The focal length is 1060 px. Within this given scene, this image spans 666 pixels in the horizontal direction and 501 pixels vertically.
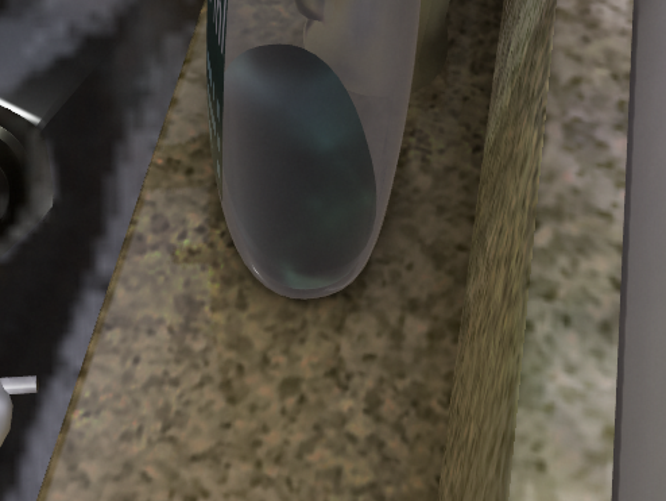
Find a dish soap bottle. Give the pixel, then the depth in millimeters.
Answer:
(313, 112), 246 millimeters

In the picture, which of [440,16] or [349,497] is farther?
[440,16]

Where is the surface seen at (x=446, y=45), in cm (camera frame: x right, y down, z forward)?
(4.0, -7.2, 37.8)

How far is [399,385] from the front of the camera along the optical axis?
0.32 metres

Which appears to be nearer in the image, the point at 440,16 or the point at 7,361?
the point at 440,16

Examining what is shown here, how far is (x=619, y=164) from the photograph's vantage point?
244 millimetres

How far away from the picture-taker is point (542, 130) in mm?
248

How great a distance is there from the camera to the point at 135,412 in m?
0.30

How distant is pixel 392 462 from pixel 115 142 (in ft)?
0.97

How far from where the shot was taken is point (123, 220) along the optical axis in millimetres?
517

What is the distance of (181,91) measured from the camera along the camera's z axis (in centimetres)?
36.5

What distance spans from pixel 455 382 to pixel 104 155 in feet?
0.94

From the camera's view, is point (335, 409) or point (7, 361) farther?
point (7, 361)

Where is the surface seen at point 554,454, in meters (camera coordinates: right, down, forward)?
(0.043, 0.039, 0.205)

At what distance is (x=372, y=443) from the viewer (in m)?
0.30

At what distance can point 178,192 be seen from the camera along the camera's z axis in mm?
343

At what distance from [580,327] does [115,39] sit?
0.42m

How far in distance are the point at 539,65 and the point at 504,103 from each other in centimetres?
5.7
